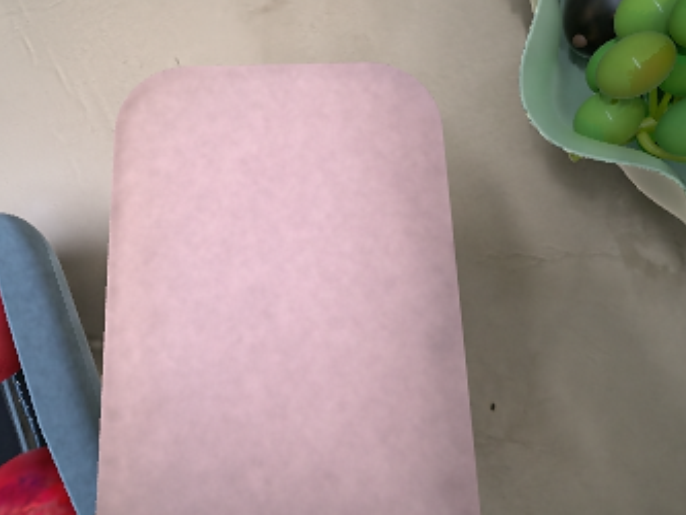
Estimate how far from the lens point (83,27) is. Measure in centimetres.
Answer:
18.7 cm
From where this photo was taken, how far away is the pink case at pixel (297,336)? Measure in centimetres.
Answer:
7.6 cm
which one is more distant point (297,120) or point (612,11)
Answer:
Point (612,11)
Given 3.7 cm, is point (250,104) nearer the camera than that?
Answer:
No
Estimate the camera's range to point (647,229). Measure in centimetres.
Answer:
21.6 cm
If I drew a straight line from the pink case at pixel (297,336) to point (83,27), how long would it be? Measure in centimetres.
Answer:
20.9 cm
